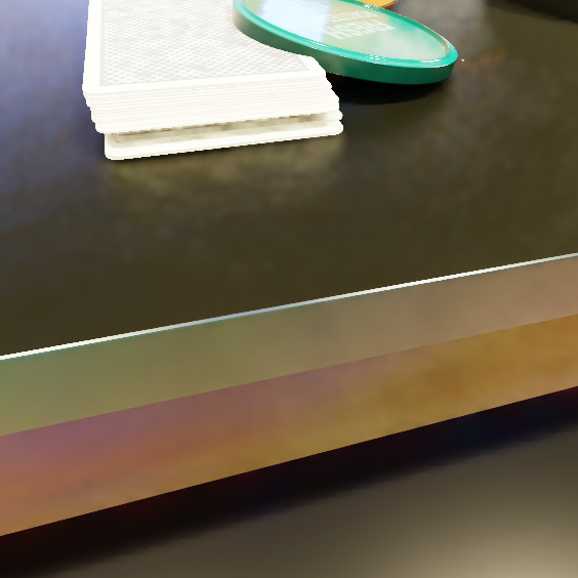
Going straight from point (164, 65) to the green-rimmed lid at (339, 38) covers 6.1 cm.
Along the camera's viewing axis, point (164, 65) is 13.1 cm out.
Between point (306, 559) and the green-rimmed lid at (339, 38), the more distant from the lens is point (306, 559).
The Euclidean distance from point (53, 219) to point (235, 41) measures 8.6 cm.
